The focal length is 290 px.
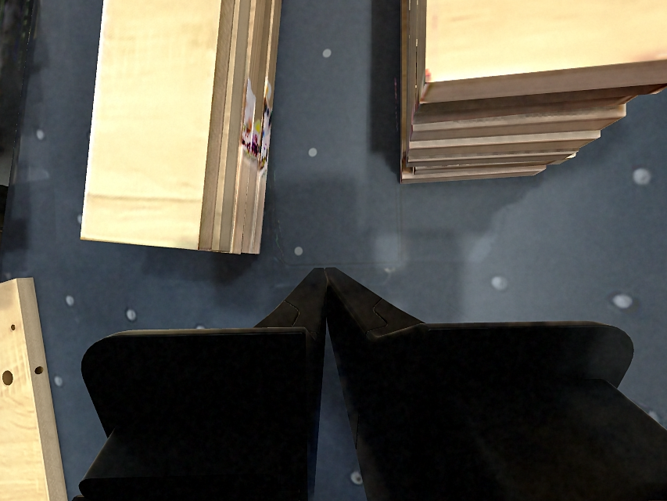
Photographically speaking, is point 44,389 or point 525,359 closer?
point 525,359

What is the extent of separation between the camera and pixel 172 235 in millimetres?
169

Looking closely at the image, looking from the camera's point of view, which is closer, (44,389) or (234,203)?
(234,203)

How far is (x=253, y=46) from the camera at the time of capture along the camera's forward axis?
20.1 cm

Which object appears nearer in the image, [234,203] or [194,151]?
[194,151]

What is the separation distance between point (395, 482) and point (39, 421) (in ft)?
1.246

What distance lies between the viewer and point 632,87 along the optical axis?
11.8 centimetres

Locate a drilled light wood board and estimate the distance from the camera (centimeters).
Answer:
(23,443), 25.4 centimeters

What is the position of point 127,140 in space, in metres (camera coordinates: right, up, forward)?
(-0.135, 0.071, 0.176)

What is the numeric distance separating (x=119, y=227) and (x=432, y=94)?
0.631 ft

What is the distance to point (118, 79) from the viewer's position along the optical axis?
0.586 feet

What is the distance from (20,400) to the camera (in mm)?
256

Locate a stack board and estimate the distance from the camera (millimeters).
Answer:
(479, 166), 195 millimeters

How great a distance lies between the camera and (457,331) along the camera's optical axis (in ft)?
0.123

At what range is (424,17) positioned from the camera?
10.9 cm

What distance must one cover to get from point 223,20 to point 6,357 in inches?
14.53

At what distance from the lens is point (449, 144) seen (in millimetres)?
163

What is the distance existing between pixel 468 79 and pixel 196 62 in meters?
0.157

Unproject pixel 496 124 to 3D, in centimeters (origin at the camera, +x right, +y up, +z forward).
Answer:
(7.7, 6.0, 14.6)
